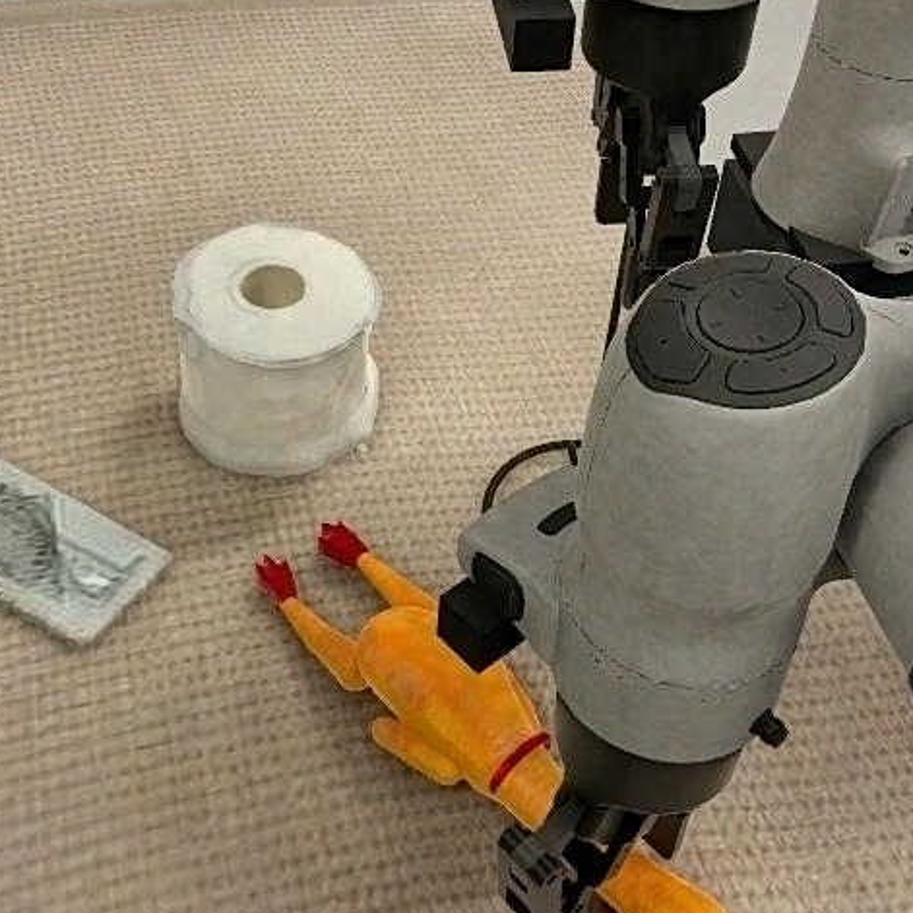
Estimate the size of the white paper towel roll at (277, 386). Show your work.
Physical span ≈ 16.2 cm
Edge pixels: (277, 222), (277, 476)
Span in pixels = 476 - 222 = 254 px
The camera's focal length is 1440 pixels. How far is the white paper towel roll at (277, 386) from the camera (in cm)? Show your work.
Distance from the camera = focal length × physical span / span in pixels = 1440 × 16.2 / 254 = 91.8 cm
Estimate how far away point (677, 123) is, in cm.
63.3
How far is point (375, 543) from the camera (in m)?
0.859
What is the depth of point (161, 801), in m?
0.729
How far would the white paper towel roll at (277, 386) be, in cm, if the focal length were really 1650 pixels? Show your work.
Distance from the camera = focal length × physical span / span in pixels = 1650 × 16.2 / 254 = 105.2 cm
